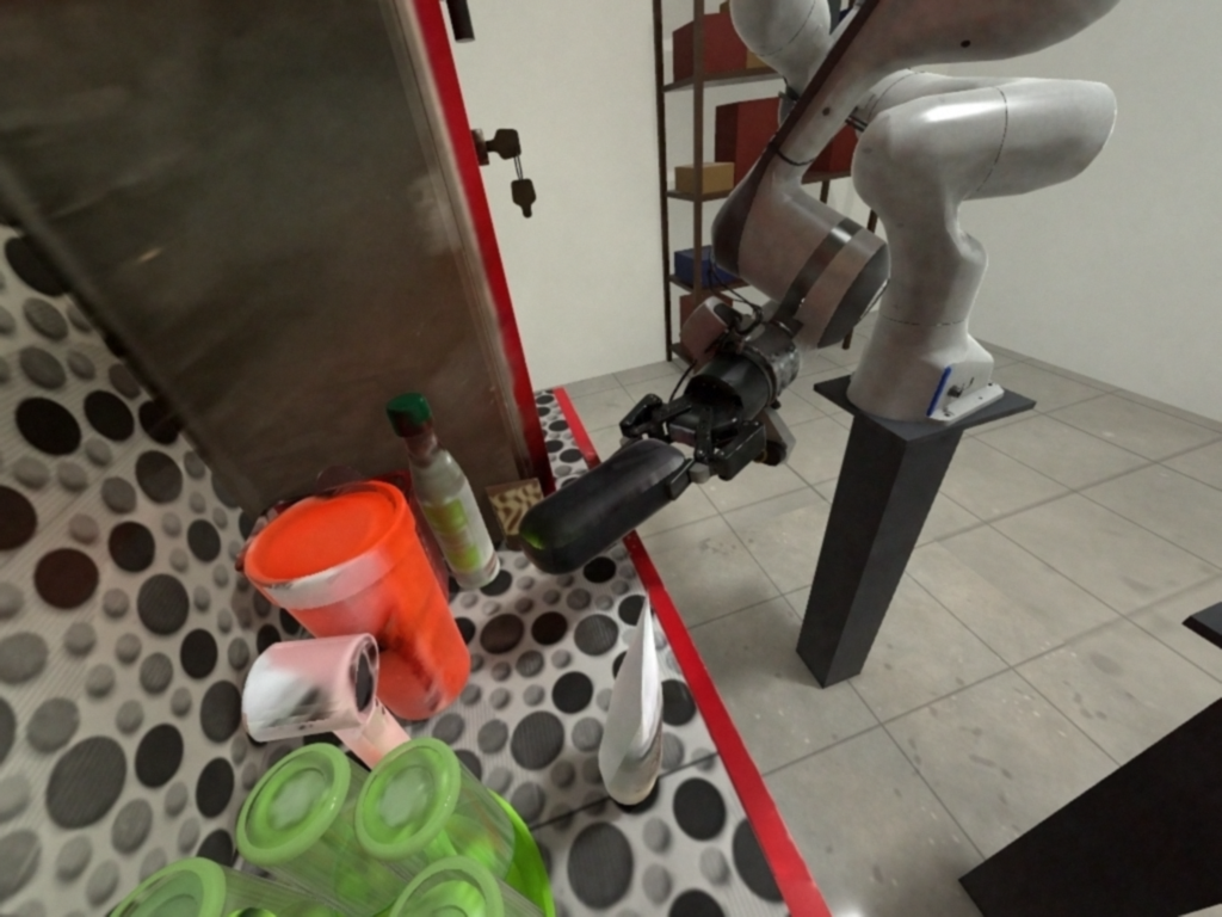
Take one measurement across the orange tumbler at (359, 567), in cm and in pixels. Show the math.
Real span ≈ 20.4 cm
Endpoints: (291, 506), (470, 668)
Apparent span = √((470 - 291)² + (668 - 506)²) = 241 px
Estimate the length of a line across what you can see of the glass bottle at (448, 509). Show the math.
Real span ≈ 5.0 cm
Endpoints: (426, 519), (474, 498)
Apparent span = √((474 - 426)² + (519 - 498)²) = 52 px
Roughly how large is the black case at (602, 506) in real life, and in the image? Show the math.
Real span ≈ 16.3 cm
Endpoints: (526, 557), (683, 452)
Apparent span = √((683 - 526)² + (557 - 452)²) = 189 px
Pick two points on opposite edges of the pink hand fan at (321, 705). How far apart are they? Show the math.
Real span ≈ 8.1 cm
Endpoints: (242, 714), (379, 700)
Apparent span = √((379 - 242)² + (714 - 700)²) = 138 px
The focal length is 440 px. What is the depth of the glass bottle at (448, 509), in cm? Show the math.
Depth = focal length · real span / apparent span = 440 · 5.0 / 52 = 42.3 cm
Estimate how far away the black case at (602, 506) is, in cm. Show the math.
Depth = focal length · real span / apparent span = 440 · 16.3 / 189 = 37.9 cm
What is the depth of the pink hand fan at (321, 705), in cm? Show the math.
Depth = focal length · real span / apparent span = 440 · 8.1 / 138 = 25.8 cm
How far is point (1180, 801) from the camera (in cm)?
47.8
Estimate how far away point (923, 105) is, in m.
0.484
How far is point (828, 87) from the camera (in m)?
0.359
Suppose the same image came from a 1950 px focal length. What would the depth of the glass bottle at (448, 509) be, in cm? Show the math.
Depth = focal length · real span / apparent span = 1950 · 5.0 / 52 = 187.5 cm
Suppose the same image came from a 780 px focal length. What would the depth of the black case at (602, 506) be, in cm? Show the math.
Depth = focal length · real span / apparent span = 780 · 16.3 / 189 = 67.3 cm
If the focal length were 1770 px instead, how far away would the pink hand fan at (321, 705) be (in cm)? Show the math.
Depth = focal length · real span / apparent span = 1770 · 8.1 / 138 = 103.9 cm
